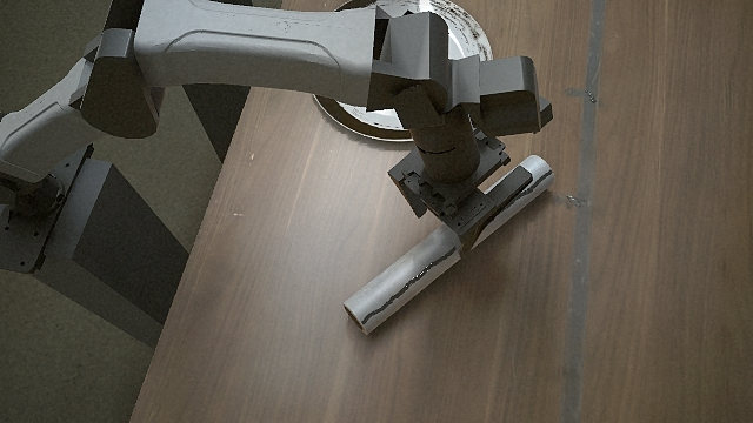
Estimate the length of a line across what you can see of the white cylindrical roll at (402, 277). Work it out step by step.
Real size ≈ 4.4 cm
Edges: (392, 264), (416, 294)
Size in pixels = √((416 - 392)² + (294 - 264)²) = 38 px
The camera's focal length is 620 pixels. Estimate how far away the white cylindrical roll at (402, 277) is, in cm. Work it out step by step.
Depth = focal length · real size / size in pixels = 620 · 4.4 / 38 = 71.8 cm
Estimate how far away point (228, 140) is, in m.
1.509
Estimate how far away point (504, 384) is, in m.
0.710
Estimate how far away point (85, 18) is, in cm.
205.6
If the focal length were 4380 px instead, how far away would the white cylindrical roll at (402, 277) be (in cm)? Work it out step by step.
Depth = focal length · real size / size in pixels = 4380 · 4.4 / 38 = 507.2 cm
